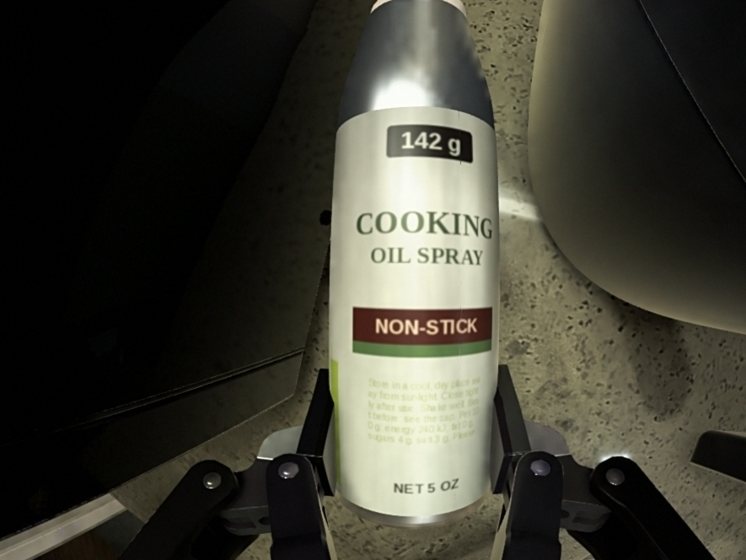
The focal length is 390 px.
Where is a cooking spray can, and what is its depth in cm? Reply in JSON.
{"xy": [417, 65], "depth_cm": 10.4}
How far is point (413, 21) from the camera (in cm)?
11.0
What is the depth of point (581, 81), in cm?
9.4
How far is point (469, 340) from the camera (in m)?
0.100
